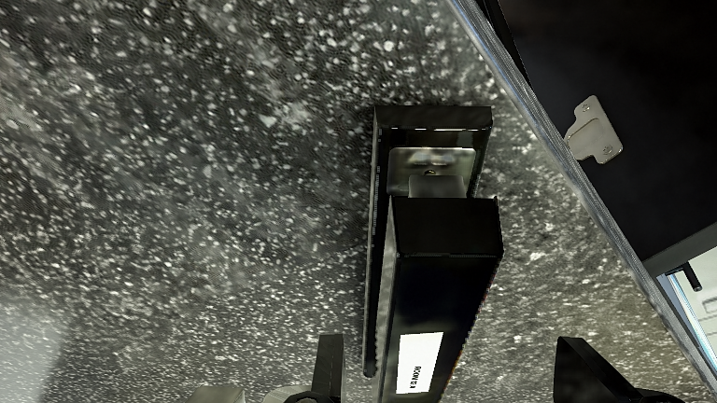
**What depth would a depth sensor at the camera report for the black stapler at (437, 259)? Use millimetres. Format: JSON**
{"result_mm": 131}

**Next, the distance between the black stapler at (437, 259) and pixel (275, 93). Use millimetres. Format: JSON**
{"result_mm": 73}

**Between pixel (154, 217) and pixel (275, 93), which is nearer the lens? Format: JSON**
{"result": "pixel (275, 93)"}

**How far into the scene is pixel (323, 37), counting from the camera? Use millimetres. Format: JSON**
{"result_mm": 149}

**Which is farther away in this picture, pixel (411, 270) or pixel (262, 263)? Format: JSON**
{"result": "pixel (262, 263)"}

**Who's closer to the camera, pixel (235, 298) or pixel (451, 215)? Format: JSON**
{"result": "pixel (451, 215)"}

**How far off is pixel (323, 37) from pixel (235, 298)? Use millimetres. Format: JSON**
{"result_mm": 139}

